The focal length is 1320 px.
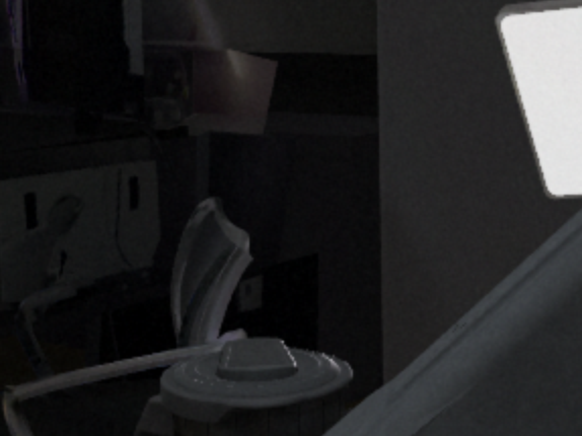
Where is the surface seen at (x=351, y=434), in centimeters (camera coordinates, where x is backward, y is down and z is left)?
(-31.9, 5.3, -1.5)

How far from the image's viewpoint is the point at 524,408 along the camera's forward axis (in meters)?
0.302

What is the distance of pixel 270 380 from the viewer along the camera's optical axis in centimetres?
57.8

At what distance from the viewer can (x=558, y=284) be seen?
0.297 m

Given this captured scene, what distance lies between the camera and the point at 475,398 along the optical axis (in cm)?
30.4

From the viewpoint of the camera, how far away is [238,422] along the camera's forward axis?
566 millimetres

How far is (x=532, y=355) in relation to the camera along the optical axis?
0.300 meters

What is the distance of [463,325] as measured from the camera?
12.67 inches

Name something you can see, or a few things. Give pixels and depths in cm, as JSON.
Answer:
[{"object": "flask lid", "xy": [215, 388], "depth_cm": 57.2}]

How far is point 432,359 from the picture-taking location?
31.9cm
